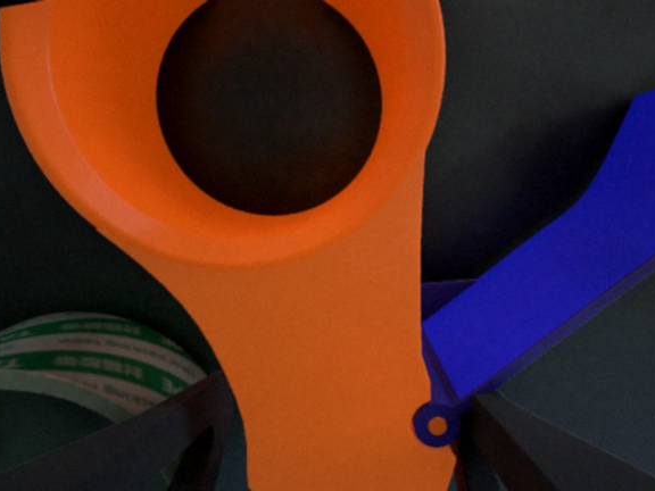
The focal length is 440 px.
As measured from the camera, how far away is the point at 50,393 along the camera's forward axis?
4.49 inches

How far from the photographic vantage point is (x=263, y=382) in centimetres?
9.2

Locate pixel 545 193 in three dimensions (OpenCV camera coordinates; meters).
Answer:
(0.072, -0.017, 0.140)

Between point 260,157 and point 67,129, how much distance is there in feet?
0.182

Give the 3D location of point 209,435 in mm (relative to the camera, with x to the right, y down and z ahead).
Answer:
(-29, 47, 113)

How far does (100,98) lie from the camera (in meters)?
0.104

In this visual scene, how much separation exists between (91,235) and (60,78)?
2.44 inches

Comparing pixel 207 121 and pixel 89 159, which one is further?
pixel 207 121

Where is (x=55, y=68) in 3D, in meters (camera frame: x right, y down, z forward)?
(-0.052, -0.034, 0.091)

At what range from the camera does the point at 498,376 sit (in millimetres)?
89

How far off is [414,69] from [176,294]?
0.210 feet

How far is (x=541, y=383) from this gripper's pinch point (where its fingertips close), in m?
0.084

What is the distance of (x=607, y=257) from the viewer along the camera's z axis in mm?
96

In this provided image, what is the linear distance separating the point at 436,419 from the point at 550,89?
106 millimetres

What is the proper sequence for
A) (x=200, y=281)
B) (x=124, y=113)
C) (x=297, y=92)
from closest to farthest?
(x=200, y=281), (x=124, y=113), (x=297, y=92)

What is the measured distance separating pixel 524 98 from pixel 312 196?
7.3cm

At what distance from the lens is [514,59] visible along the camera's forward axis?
13.1cm

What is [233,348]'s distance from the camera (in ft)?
0.299

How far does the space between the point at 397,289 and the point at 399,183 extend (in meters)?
0.021

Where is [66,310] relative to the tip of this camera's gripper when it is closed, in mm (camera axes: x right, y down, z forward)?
(-85, -18, 26)

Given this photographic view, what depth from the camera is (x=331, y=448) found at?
0.093 meters

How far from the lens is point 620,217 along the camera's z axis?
0.108 metres

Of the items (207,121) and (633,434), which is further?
(633,434)

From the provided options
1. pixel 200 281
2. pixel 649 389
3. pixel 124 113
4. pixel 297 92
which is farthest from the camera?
pixel 649 389

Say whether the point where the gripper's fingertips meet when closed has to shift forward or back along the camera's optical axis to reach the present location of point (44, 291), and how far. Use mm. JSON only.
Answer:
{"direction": "forward", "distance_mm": 25}

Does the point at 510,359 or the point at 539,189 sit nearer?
the point at 510,359

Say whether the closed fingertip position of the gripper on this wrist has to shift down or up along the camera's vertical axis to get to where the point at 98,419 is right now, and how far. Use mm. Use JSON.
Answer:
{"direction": "down", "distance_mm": 20}
